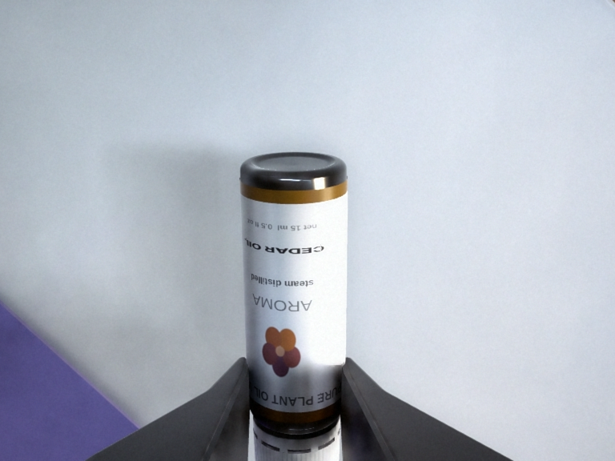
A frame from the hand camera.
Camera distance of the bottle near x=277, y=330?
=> 15.6 cm or so.
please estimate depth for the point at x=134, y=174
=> Depth: 19.8 cm.
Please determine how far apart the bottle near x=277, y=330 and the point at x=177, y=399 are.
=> It comes to 7.7 cm.
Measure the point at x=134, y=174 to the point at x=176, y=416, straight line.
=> Somewhere around 8.8 cm.
